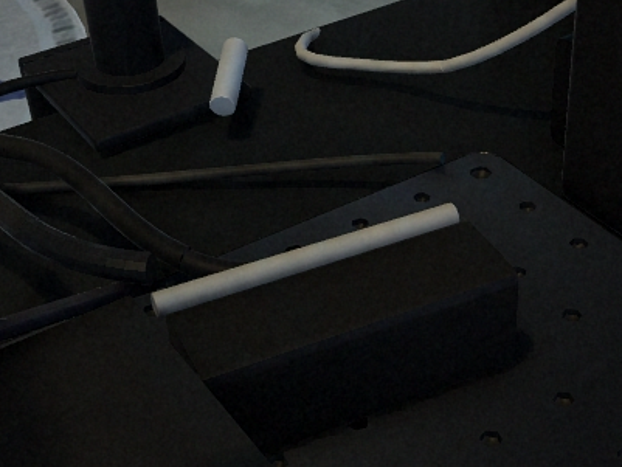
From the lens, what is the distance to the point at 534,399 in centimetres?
32.0

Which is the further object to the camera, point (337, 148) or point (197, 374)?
point (337, 148)

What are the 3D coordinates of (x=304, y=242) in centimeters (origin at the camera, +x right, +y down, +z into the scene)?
(-0.2, 0.3, 38.4)

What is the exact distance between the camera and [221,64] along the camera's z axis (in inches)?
18.00

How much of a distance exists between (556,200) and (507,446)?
11.4cm

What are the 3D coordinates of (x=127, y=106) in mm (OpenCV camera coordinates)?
(-72, -50, 467)

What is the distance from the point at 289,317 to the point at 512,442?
2.68 inches

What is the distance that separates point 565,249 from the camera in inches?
14.67

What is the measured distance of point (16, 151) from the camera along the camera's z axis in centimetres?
39.6

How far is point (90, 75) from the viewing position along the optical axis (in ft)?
1.578

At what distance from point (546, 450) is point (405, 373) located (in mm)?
42

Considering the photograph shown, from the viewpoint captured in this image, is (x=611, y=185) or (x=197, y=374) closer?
(x=197, y=374)

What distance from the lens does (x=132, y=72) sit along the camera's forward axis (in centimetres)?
47.8

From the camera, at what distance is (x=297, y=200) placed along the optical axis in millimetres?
424

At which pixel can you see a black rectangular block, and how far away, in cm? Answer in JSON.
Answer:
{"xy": [354, 307], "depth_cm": 30.2}

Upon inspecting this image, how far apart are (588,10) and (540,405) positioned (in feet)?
0.419

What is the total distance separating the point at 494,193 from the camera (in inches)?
15.74
